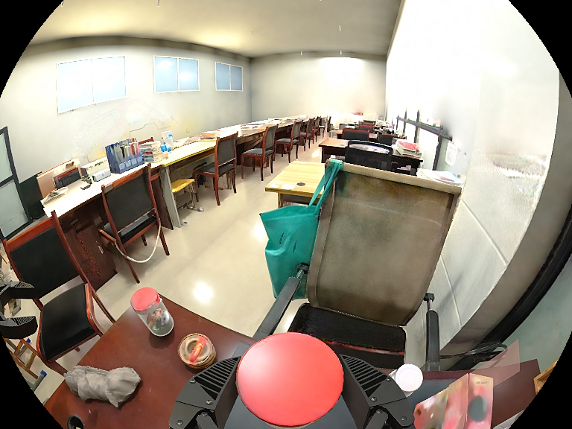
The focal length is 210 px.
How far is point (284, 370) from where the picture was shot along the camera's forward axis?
0.375ft

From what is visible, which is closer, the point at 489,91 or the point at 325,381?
the point at 325,381

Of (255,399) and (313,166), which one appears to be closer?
(255,399)

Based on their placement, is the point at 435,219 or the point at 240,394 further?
the point at 435,219

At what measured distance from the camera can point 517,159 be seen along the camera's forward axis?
0.336 metres

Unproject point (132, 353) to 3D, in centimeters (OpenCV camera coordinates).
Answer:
(-36.2, 32.7, 33.2)

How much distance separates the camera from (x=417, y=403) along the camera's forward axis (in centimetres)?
24.4

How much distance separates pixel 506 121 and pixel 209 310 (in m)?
1.805

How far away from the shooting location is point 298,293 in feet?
2.785

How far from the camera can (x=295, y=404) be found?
0.305ft

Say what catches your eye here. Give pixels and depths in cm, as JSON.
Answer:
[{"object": "red lidded jar", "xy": [162, 326], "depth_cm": 38.3}, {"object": "wooden chair", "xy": [53, 256], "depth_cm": 65.8}, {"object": "office chair", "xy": [374, 294], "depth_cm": 72.4}, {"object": "grey rag", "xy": [121, 389], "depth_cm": 22.7}, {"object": "round tin", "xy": [200, 353], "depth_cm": 34.6}, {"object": "teal tote bag", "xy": [294, 237], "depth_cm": 74.3}]

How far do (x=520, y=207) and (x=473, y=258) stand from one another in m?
0.293

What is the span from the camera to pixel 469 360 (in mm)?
511

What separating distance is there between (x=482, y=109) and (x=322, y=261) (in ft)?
2.927

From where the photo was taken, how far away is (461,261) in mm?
635

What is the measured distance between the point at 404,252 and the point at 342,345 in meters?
0.419

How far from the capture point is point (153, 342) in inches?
14.72

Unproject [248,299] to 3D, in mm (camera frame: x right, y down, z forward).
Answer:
(-265, 595, 1403)
